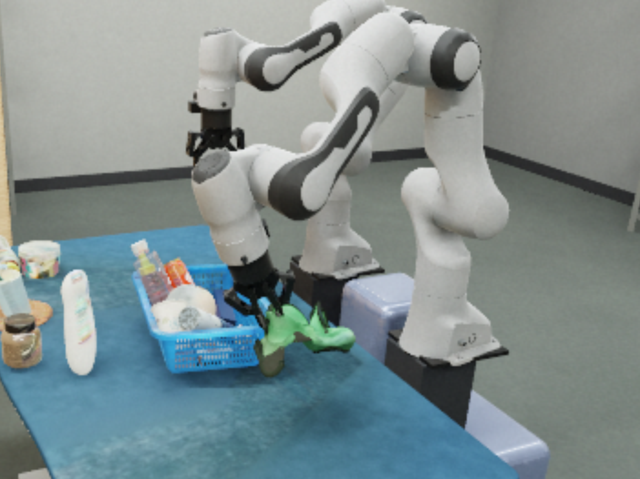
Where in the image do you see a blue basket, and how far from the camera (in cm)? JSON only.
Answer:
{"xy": [172, 343], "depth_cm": 149.0}

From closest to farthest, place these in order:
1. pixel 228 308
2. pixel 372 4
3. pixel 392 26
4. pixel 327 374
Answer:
pixel 392 26 → pixel 327 374 → pixel 228 308 → pixel 372 4

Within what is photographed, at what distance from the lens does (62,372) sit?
4.930 feet

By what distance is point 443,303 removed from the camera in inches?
65.09

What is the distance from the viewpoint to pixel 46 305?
177.6 cm

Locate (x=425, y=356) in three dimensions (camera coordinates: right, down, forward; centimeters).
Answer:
(22.6, 25.1, 168.3)

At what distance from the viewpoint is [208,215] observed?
1.22 m

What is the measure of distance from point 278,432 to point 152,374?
0.31 metres

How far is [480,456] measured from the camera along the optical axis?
1.36 meters

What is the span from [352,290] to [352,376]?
16.15 inches

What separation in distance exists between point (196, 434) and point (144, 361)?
0.29 m

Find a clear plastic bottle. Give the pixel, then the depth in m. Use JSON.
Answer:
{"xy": [157, 294], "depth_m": 1.664}

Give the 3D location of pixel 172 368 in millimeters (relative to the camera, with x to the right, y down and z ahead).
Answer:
(-296, 261, 1525)

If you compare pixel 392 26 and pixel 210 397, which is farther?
pixel 210 397

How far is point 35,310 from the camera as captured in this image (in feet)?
5.72

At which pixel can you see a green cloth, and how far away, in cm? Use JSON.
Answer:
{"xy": [320, 334], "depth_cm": 140.4}

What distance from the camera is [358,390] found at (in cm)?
153.8

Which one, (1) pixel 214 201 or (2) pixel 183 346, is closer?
(1) pixel 214 201

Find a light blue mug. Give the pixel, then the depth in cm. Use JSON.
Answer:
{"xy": [13, 286], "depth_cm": 166.3}

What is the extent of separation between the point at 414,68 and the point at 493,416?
1136 millimetres

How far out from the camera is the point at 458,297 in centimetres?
166.1
